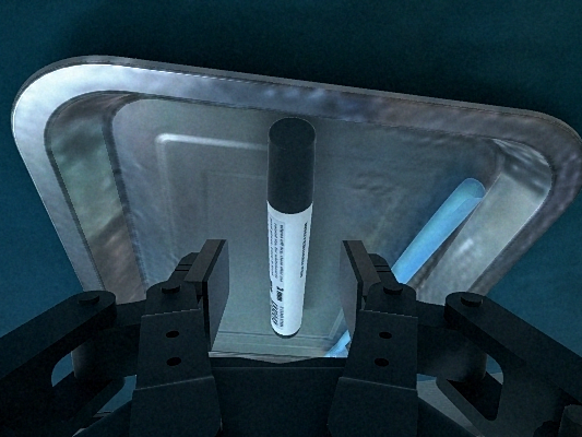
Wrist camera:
Query: How far is the black marker at 292,234 from the light blue toothbrush at 443,221? Measure in metres. Format: JSON
Result: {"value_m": 0.061}
Query: How far is pixel 178,117 from pixel 579,241? Measure in metres. Format: JSON
Result: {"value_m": 0.186}
Query: How far is pixel 229,251 from pixel 398,123? Measure in metres. Format: JSON
Result: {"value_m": 0.112}
Query: How far is pixel 539,201 from pixel 19,181? Measure in metres. Format: JSON
Result: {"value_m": 0.199}
Query: Looking at this photo, what's the depth of pixel 398,123? Measure in metres. Format: JSON
Result: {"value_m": 0.132}
Query: Range to pixel 579,241? Measure in metres. Format: JSON
Result: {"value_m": 0.208}
Query: does the light blue toothbrush at 443,221 sit closer to the lens than pixel 178,117 does
Format: JSON
Result: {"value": false}
